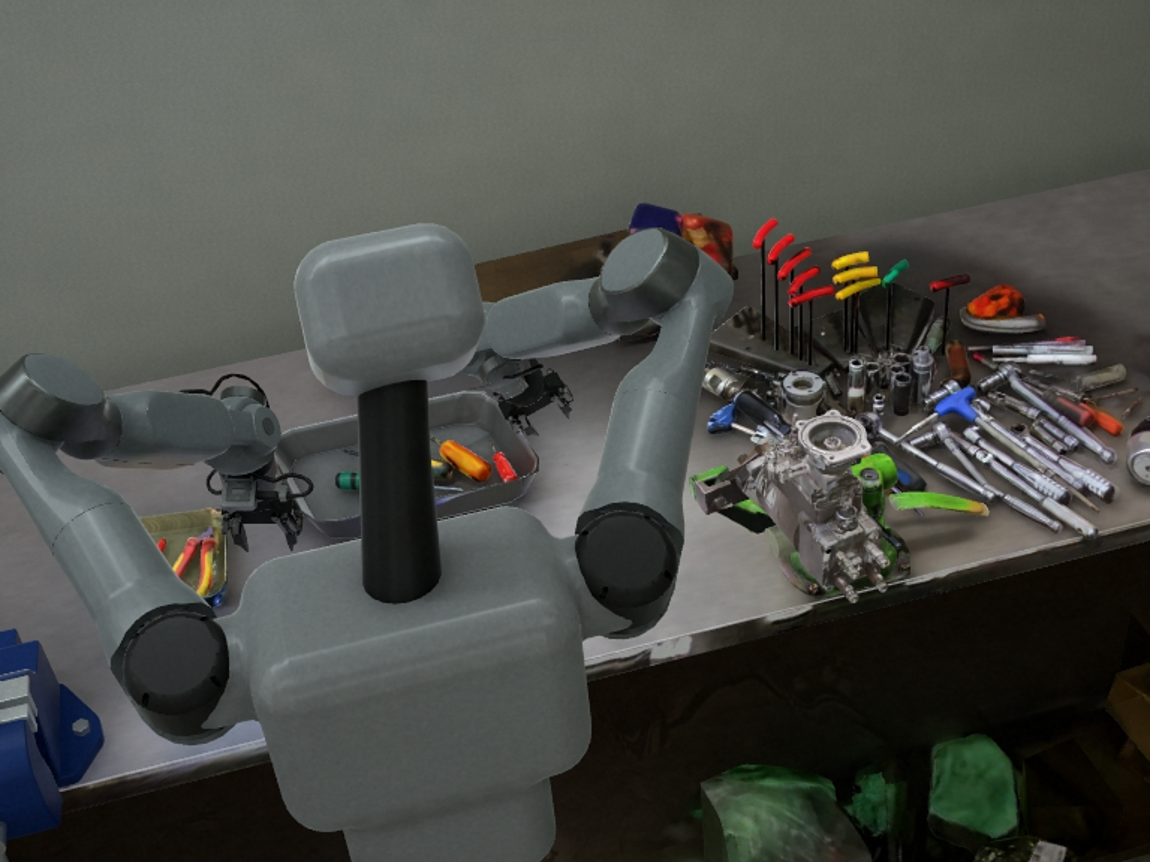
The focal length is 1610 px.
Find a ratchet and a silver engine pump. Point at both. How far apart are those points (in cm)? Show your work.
Ratchet: pixel (1099, 487), depth: about 224.2 cm
Silver engine pump: pixel (810, 457), depth: about 177.7 cm
Offset across the image: about 47.3 cm
Depth offset = 224.2 - 177.7 = 46.5 cm
Straight-line distance = sqrt(offset across the image^2 + depth offset^2) = sqrt(47.3^2 + 46.5^2) = 66.3 cm
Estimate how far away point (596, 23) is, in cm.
266.5
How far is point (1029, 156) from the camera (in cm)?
305.0
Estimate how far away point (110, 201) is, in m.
2.63
